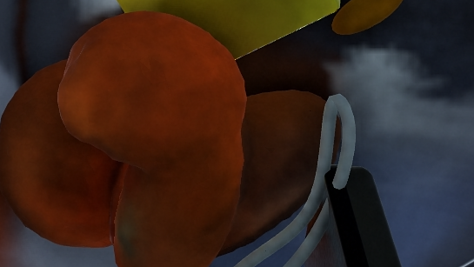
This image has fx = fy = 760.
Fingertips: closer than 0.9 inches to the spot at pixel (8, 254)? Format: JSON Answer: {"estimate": false}
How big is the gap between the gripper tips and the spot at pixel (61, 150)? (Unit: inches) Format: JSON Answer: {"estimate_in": 0.8}
